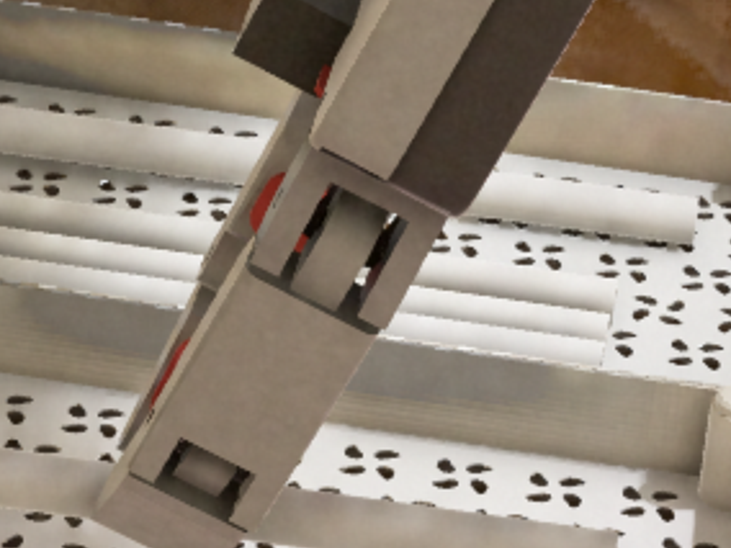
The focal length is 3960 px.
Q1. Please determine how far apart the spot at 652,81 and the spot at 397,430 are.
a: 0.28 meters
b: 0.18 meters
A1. a

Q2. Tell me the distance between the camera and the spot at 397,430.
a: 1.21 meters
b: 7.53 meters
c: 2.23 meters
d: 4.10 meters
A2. a

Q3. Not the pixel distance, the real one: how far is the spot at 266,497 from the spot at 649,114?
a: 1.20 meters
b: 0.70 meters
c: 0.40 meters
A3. c

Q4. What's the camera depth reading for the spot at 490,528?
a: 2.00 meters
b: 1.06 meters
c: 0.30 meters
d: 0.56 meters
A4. b

